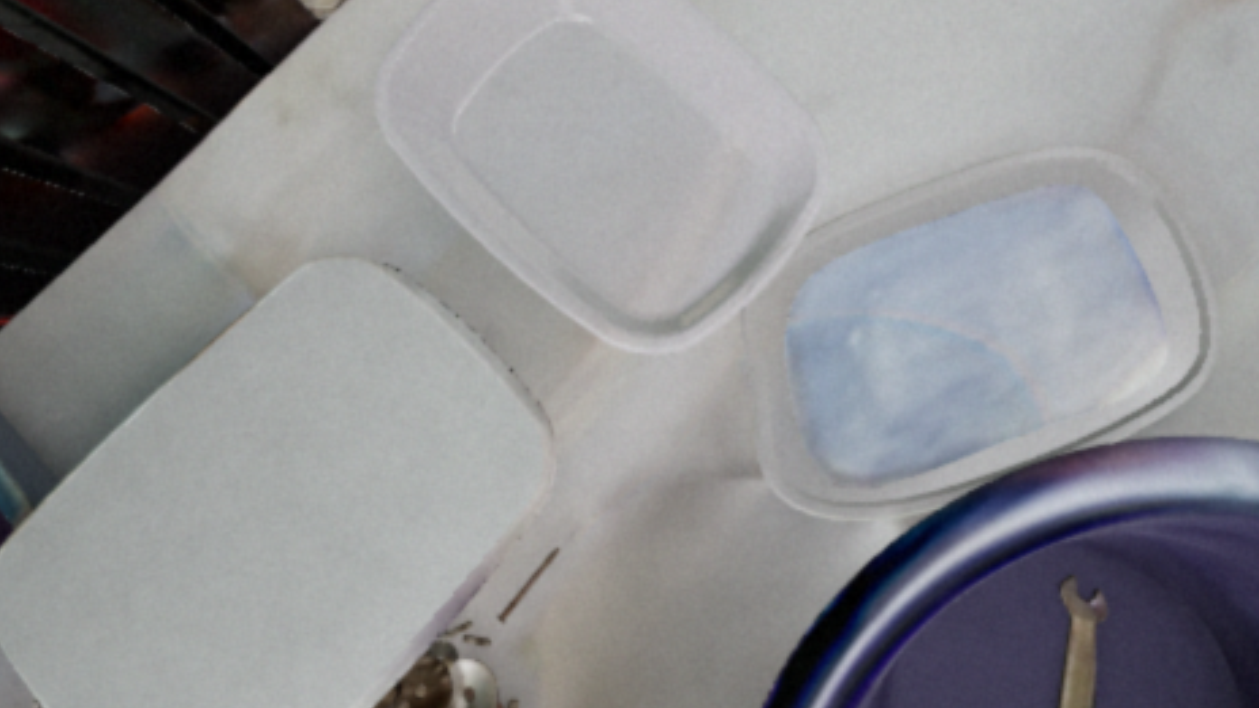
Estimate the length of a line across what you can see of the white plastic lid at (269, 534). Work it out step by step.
True size ~ 15.0 cm
Endpoints: (141, 405), (406, 671)
Size in the image = sqrt((406 - 141)**2 + (671 - 405)**2) = 375 px
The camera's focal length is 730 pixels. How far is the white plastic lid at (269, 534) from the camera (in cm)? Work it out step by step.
Distance = focal length * true size / size in the image = 730 * 15.0 / 375 = 29.2 cm
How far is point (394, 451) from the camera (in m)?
0.29
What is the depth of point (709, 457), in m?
0.37
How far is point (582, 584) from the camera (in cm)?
35.5
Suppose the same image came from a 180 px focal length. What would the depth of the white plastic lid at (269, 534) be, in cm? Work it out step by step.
Distance = focal length * true size / size in the image = 180 * 15.0 / 375 = 7.2 cm
